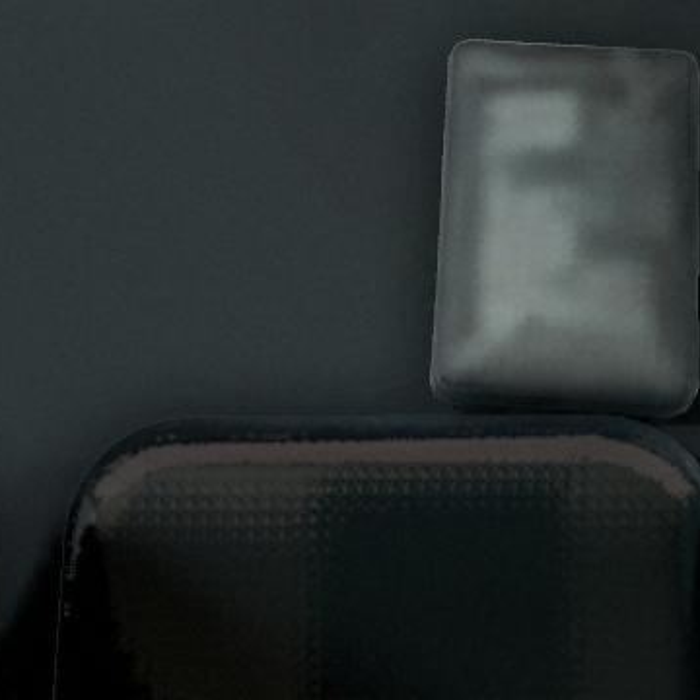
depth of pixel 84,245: 10 centimeters
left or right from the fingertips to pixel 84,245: left
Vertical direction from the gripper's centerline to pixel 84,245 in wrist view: up
